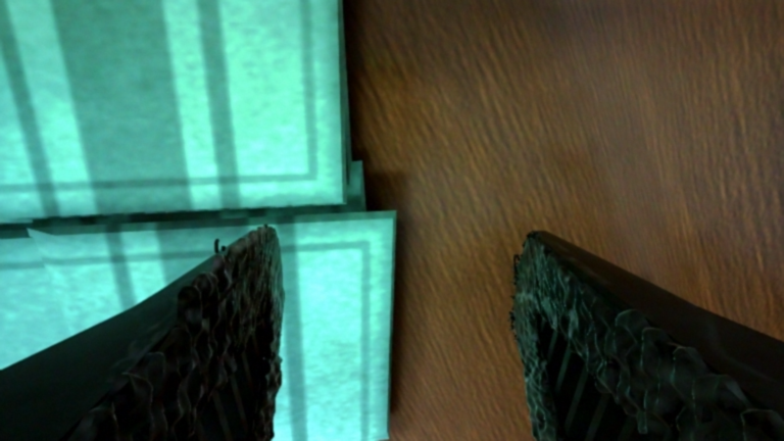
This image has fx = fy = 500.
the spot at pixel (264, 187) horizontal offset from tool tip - Left by 3 cm.
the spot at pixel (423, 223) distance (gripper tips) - 5 cm.
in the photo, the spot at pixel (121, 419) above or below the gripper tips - Below.
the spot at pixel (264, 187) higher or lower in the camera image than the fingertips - Higher.
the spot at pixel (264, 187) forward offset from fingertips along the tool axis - 3 cm.
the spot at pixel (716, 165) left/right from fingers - Right by 9 cm.
